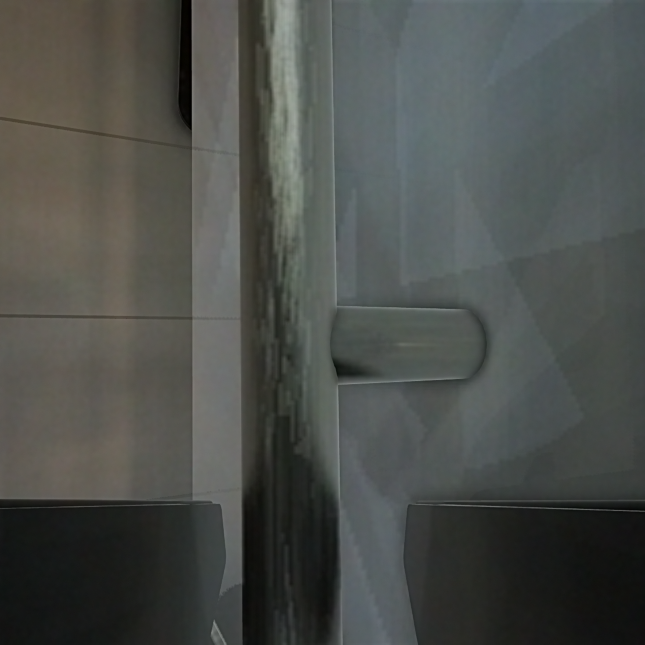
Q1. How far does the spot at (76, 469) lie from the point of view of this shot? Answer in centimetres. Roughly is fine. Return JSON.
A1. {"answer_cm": 52}

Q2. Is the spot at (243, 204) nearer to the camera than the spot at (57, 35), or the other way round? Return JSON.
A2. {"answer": "spot at (243, 204)"}

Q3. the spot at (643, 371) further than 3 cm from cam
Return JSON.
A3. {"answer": true}

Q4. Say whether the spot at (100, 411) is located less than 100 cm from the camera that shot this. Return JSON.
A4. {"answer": true}

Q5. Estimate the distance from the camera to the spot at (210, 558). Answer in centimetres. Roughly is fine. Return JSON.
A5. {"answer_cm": 7}

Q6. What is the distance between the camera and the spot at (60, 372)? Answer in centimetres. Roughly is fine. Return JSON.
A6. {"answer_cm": 52}

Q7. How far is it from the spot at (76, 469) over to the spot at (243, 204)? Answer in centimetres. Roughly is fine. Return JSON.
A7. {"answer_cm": 54}

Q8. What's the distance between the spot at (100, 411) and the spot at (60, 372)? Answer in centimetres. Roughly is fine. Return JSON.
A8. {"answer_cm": 6}

